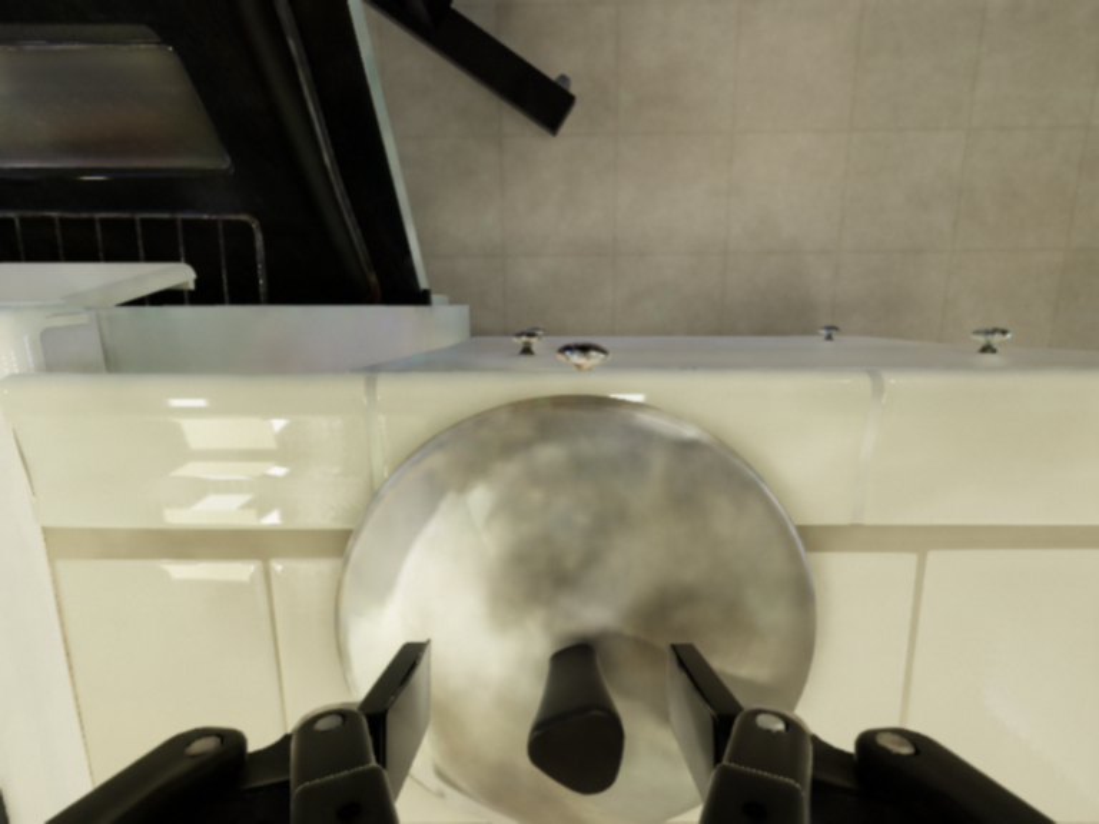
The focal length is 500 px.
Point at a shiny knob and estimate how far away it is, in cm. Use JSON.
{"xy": [568, 354], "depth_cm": 27.4}
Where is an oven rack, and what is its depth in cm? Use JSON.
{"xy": [57, 215], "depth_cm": 45.5}
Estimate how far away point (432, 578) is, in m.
0.15
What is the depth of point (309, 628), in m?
0.17
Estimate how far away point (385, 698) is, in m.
0.10
